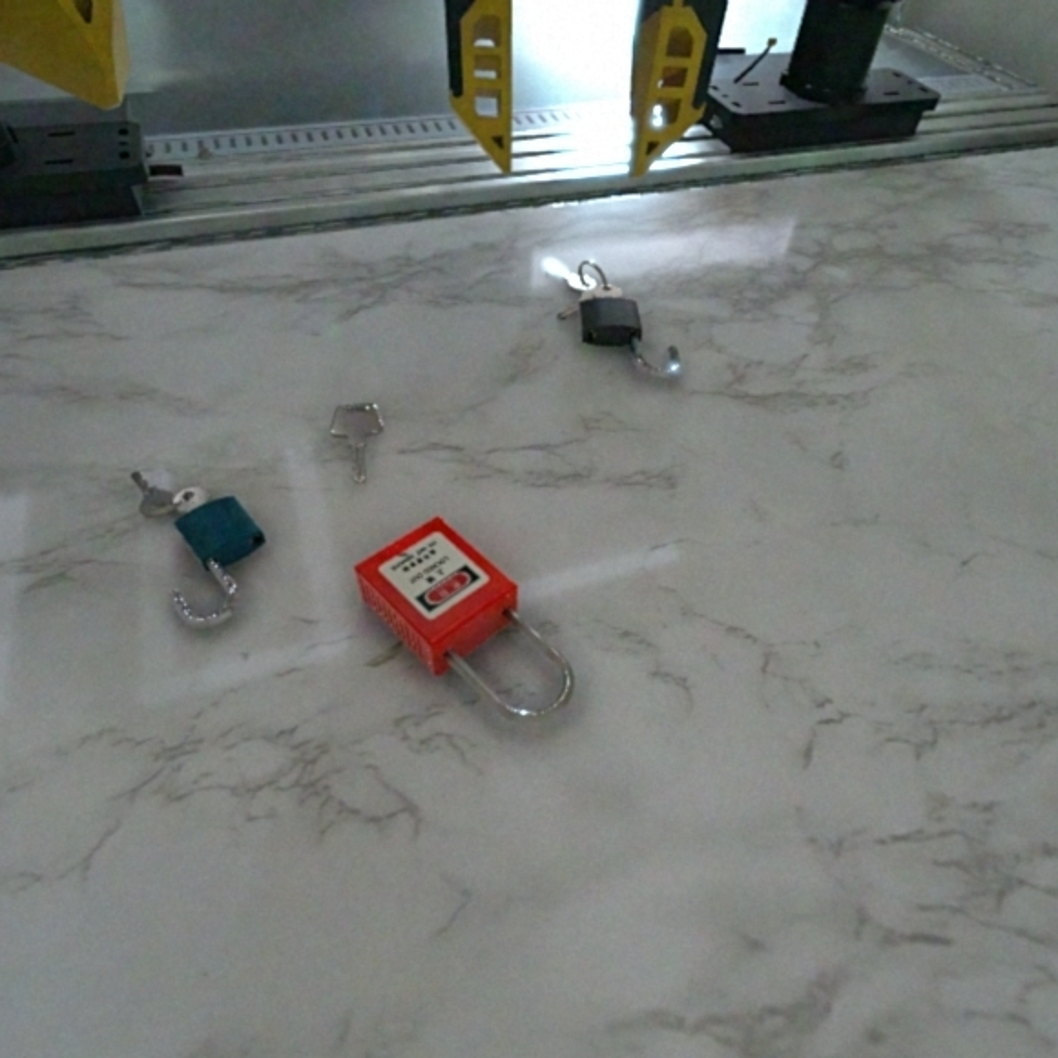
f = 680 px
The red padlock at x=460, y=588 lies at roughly 23.7 cm from the camera.
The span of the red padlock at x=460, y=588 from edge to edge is 4.2 cm.
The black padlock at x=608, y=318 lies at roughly 35.9 cm from the camera.
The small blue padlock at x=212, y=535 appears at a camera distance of 25.7 cm.
